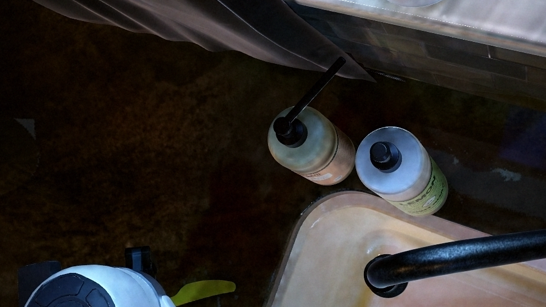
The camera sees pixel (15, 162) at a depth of 95 cm.
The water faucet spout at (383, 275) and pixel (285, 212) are 32 cm apart.
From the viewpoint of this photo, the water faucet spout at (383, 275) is 47 cm away.
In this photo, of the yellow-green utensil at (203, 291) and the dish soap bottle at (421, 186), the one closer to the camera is the dish soap bottle.
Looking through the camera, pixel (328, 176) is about 72 cm away.
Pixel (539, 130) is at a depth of 70 cm.
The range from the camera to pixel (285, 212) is 78 cm.
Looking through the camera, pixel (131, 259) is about 71 cm away.
